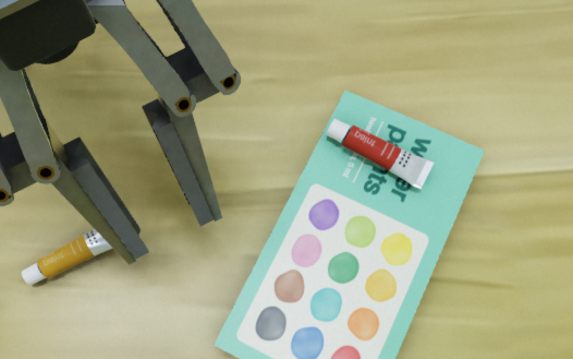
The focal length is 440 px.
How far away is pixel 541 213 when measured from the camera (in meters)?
0.308

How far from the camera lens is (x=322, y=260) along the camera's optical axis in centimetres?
25.7

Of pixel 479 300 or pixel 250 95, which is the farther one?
pixel 250 95

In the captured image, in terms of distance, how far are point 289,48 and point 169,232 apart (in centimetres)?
15.7

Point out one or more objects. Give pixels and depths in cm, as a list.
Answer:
- red paint tube (357, 142): 27.4 cm

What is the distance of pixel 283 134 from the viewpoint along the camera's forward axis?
12.18 inches

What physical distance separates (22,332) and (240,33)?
251 mm

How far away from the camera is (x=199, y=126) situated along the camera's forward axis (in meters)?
0.305

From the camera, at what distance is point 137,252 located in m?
0.203

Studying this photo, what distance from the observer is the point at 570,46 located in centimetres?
36.0

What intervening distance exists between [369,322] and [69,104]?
0.245 metres

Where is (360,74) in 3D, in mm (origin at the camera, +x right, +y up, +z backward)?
(45, 68, -334)

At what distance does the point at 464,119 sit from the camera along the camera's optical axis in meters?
0.329

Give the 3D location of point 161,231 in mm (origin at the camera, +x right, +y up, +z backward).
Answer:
(-83, -34, -273)

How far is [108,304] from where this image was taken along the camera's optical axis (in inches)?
9.87

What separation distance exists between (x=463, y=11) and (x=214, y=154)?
20.7cm

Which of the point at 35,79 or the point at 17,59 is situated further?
the point at 35,79

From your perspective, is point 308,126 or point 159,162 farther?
point 308,126
